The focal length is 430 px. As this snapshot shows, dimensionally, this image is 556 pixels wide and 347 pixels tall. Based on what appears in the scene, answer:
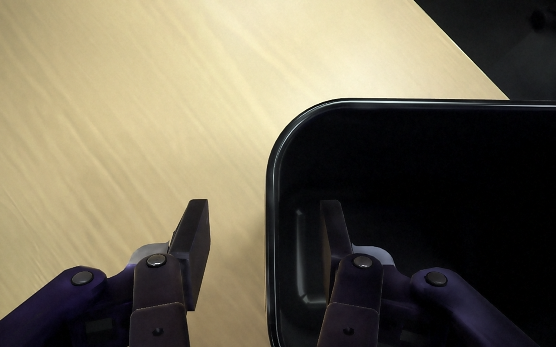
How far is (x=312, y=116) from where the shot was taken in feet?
0.602

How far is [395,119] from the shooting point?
19.9cm

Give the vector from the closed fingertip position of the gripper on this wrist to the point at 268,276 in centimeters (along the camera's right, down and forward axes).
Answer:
(0.1, 2.2, 0.4)

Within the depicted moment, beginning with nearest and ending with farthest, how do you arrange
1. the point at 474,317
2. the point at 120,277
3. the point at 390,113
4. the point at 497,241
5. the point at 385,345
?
the point at 474,317
the point at 120,277
the point at 390,113
the point at 385,345
the point at 497,241

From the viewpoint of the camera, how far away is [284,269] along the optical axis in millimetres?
320

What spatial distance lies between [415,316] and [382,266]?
15 mm

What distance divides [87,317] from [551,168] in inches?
10.41

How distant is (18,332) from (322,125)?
0.469ft

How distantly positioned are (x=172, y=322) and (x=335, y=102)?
12.1 centimetres

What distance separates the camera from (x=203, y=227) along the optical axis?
151 mm

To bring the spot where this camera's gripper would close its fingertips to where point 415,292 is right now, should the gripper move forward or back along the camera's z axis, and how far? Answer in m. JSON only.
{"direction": "back", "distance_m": 0.054}

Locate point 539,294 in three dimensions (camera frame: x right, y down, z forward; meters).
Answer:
(0.171, 0.079, 0.283)

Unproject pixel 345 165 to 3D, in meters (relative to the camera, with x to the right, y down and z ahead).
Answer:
(0.044, -0.005, 0.280)

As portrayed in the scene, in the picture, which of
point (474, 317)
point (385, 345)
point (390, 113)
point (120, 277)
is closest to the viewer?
point (474, 317)

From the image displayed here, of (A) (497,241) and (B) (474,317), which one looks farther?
(A) (497,241)

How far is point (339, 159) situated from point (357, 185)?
7.2 centimetres

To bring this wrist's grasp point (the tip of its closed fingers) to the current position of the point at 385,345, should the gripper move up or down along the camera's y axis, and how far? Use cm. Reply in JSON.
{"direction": "down", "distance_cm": 8.4}

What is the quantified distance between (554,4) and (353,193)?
122.4 centimetres

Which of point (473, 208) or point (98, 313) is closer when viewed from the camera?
point (98, 313)

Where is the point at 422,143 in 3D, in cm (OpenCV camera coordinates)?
(7.9, -1.6, 23.5)

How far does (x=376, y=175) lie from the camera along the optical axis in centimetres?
30.7

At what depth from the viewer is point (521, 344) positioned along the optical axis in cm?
9.2

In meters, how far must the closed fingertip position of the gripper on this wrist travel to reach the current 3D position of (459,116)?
0.103

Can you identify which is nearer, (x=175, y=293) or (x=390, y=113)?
(x=175, y=293)

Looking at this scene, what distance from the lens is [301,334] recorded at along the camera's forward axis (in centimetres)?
27.7

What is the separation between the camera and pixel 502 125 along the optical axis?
0.683 ft

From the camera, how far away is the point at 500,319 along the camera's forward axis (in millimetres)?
99
